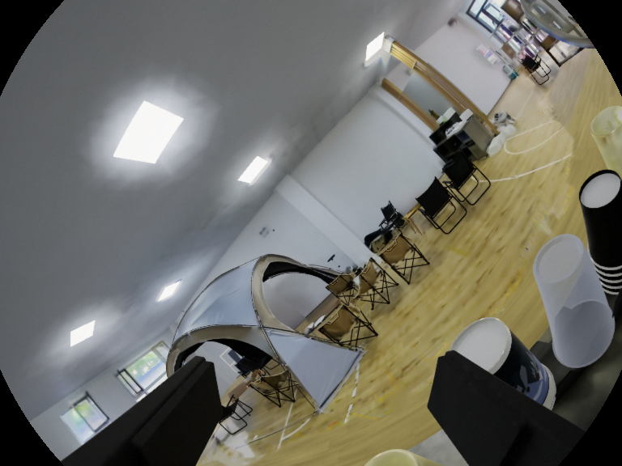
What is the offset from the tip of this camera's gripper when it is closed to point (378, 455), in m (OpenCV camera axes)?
(0.055, 0.150, 0.076)

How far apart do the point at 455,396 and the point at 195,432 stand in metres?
0.072

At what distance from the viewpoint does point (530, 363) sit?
0.113m

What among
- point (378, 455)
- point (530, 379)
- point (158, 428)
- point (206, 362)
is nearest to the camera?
point (158, 428)

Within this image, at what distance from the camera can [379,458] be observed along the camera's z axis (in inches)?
5.31

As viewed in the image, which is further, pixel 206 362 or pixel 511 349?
pixel 511 349

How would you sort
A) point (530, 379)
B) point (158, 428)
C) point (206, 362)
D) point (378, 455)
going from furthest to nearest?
1. point (378, 455)
2. point (530, 379)
3. point (206, 362)
4. point (158, 428)

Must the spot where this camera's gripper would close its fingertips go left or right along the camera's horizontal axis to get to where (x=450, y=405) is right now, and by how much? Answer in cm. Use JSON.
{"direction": "right", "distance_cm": 3.6}

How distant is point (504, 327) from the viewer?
0.439ft

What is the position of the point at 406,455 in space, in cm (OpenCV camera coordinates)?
(7.9, 18.5, 12.0)

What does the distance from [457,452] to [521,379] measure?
0.173 m

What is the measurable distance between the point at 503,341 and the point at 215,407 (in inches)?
7.68

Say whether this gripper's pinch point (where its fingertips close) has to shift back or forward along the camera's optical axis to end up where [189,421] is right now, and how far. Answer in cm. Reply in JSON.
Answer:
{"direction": "back", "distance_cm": 2.1}

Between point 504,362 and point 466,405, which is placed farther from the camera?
point 504,362

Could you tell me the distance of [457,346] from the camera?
16.6cm

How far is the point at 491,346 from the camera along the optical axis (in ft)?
0.434

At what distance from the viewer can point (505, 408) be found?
0.091 feet

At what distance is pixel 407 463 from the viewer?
11.5 cm

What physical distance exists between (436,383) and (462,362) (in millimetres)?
12

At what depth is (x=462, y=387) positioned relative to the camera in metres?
0.044

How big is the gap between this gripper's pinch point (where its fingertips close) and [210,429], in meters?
0.039

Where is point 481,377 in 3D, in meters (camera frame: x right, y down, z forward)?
(0.045, 0.038, 0.042)

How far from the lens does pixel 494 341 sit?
0.133 m

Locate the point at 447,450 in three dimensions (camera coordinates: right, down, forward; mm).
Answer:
(181, 289, 175)

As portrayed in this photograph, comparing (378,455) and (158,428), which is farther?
(378,455)

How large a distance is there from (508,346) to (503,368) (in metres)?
0.017
